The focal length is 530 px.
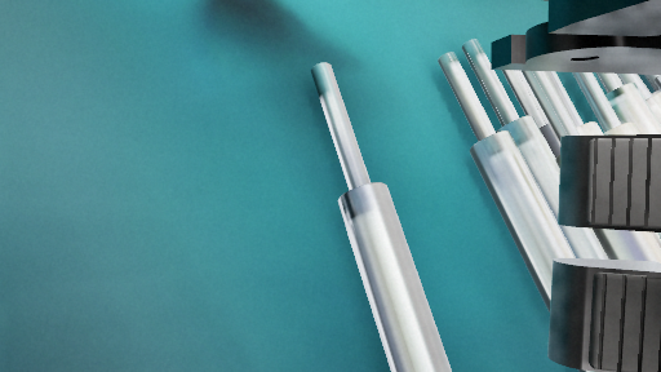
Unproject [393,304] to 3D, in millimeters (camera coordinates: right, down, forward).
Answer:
(17, 32, 142)

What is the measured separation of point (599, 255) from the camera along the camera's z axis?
0.18 metres

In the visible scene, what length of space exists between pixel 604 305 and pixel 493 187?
0.08m

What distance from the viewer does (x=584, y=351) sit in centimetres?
11.5

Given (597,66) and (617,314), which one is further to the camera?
(617,314)

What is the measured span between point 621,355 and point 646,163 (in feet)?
0.14

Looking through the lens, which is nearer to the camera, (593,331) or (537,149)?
(593,331)

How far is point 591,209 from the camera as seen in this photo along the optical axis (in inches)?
5.01

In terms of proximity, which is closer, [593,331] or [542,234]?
[593,331]

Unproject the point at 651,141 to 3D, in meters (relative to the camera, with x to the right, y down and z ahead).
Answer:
(0.073, -0.010, 0.121)

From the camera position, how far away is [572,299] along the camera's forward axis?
0.382ft

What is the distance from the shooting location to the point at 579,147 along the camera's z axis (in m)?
0.13

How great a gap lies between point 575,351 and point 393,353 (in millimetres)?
46

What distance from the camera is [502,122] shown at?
199 millimetres

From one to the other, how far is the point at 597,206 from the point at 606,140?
0.62 inches

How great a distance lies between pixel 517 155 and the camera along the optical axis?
0.599 feet

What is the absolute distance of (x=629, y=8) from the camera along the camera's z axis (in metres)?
0.04
